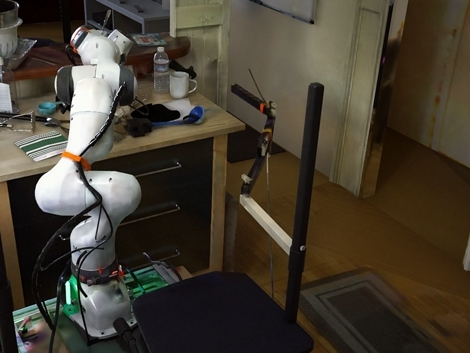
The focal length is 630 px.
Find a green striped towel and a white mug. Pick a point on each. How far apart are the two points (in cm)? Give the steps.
Green striped towel: pixel (43, 147), depth ≈ 222.5 cm
White mug: pixel (182, 80), depth ≈ 268.1 cm
Offset in the image plane ≈ 54.2 cm
Depth offset = 268.1 - 222.5 = 45.6 cm
Straight-line distance = sqrt(offset in the image plane^2 + depth offset^2) = sqrt(54.2^2 + 45.6^2) = 70.8 cm
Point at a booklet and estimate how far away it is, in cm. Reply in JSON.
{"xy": [150, 38], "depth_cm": 294.6}
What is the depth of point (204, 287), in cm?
162.4
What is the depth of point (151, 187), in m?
2.446
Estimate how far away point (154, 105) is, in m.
2.625
